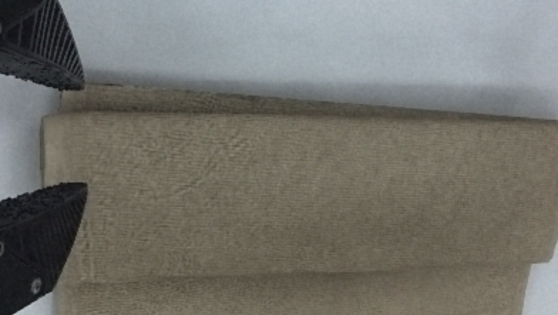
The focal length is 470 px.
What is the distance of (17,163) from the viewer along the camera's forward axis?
0.776 ft

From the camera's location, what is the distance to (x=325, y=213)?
0.274 m

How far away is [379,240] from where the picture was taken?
291mm

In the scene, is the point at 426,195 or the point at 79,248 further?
the point at 426,195

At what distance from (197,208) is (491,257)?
206mm

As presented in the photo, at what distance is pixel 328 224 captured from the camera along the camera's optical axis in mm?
276

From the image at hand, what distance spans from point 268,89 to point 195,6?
0.060 metres

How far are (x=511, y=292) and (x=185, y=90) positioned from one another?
0.289 metres

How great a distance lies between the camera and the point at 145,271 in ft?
0.813

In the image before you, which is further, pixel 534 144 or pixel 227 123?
pixel 534 144

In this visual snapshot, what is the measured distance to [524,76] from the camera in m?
0.326

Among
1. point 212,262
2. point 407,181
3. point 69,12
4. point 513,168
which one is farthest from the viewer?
point 513,168

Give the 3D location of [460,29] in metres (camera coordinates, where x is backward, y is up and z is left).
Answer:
(-0.300, 0.081, -0.114)

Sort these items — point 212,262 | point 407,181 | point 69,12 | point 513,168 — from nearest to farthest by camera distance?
point 69,12 → point 212,262 → point 407,181 → point 513,168

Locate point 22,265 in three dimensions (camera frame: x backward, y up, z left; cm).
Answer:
(-13.8, -3.2, 7.6)

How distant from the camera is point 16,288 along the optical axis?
0.135 metres

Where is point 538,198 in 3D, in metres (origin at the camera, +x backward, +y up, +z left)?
(-0.329, -0.028, -0.177)

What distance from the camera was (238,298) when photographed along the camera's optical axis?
0.289m

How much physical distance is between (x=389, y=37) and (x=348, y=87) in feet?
0.128

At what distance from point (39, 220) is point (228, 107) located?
12.4 centimetres

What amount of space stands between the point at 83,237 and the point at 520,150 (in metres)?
0.265

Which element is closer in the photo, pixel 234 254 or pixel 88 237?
pixel 88 237

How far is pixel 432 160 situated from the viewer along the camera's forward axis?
0.288 meters
